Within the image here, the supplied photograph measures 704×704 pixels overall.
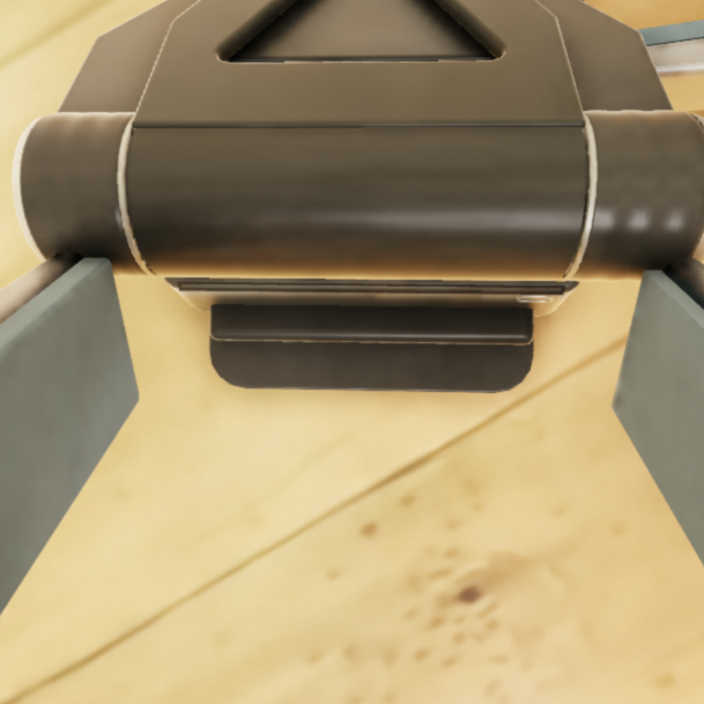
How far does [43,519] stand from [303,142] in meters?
0.050

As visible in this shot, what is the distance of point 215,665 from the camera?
155mm

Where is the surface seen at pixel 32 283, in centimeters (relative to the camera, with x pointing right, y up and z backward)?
(-3.5, 0.8, -6.6)

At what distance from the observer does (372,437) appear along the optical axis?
0.505 ft

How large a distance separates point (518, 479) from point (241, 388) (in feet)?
0.245

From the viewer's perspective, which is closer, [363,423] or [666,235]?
[666,235]

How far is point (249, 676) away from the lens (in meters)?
0.154

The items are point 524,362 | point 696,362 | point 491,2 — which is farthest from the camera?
point 524,362

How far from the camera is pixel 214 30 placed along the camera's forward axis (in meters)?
0.083

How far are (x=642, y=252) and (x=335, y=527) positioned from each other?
0.354 ft

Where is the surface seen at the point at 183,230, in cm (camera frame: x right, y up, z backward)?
(-2.0, 1.5, -7.2)

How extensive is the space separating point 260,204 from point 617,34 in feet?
0.191

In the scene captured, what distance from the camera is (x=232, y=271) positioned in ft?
0.254

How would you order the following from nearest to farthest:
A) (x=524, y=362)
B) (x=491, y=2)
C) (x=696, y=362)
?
(x=696, y=362), (x=491, y=2), (x=524, y=362)

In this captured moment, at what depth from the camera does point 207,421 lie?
15.7cm

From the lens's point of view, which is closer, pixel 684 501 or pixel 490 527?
pixel 684 501

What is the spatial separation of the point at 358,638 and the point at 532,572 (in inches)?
1.85

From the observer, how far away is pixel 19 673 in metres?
0.158

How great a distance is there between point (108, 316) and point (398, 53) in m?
0.054

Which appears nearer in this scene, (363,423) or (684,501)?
(684,501)

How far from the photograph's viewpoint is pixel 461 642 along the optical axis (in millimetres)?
152

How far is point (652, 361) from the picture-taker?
0.229 feet

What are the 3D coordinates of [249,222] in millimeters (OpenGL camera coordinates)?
(-12, 15, -71)
